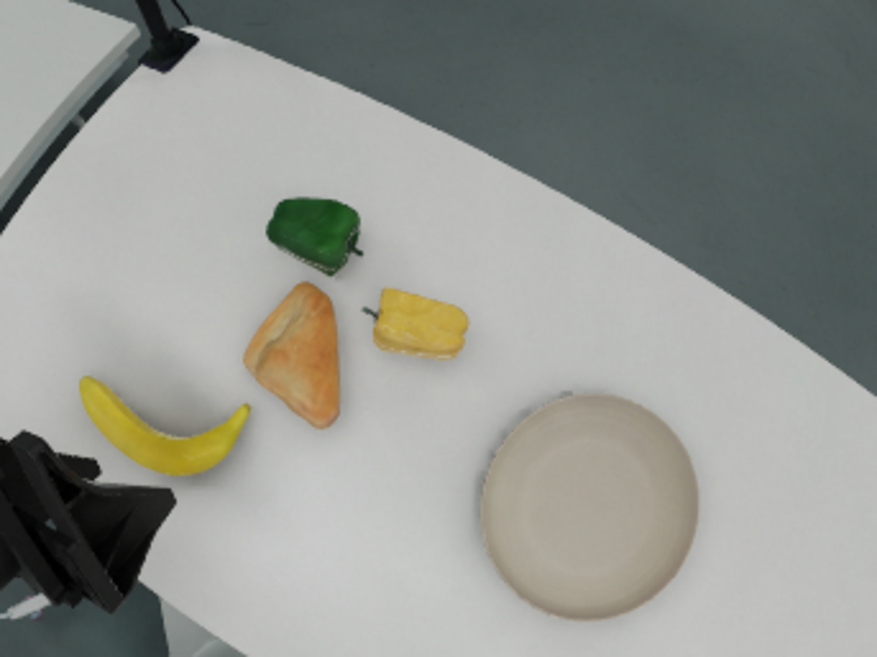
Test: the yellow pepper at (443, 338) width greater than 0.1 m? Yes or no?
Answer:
No.
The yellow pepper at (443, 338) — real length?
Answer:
Roughly 0.100 m.
